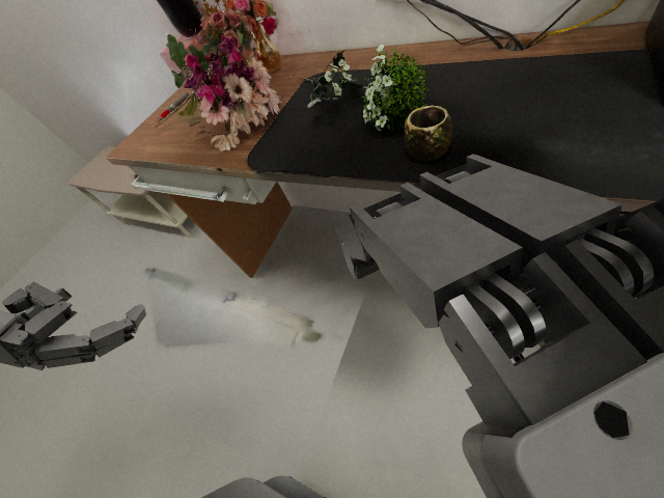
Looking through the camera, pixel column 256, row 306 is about 1.36 metres away.
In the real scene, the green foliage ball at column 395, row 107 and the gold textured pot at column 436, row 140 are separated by 0.12 metres, point to point.
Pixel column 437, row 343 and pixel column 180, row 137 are 1.01 metres apart.
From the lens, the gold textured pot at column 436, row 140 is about 0.47 metres away.
